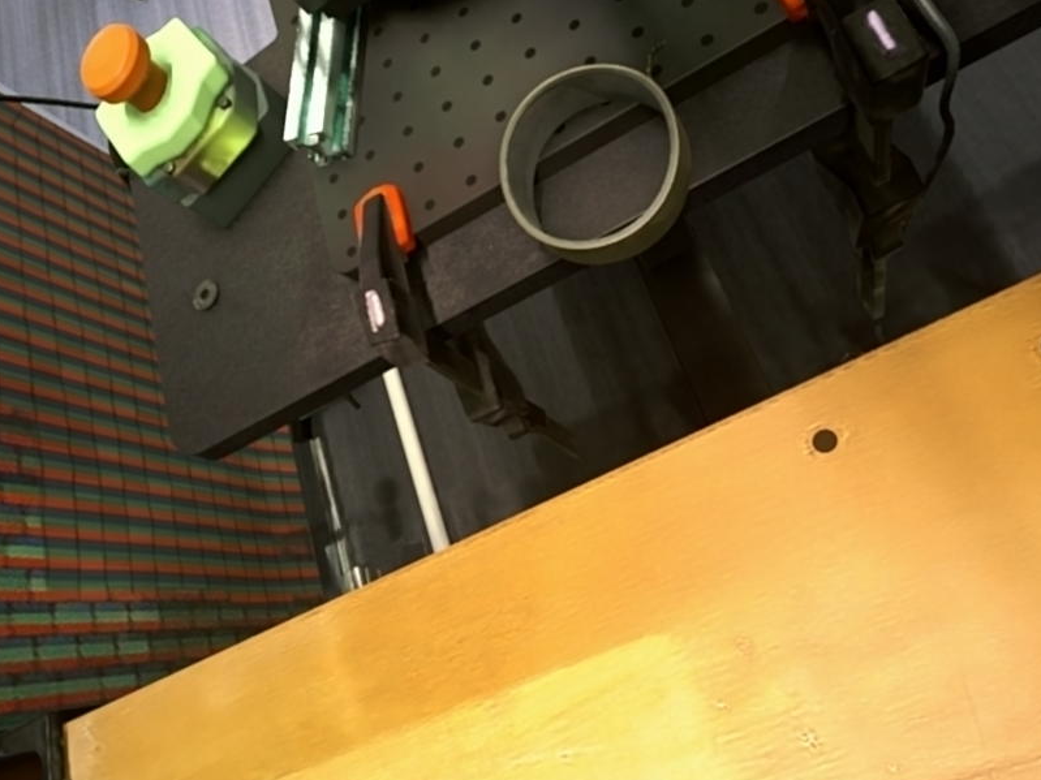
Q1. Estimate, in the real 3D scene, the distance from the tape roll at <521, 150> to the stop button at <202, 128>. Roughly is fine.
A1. 19 cm.

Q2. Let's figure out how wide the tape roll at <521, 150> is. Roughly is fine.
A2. 8 cm.

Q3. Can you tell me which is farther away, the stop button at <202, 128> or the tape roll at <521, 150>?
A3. The stop button.

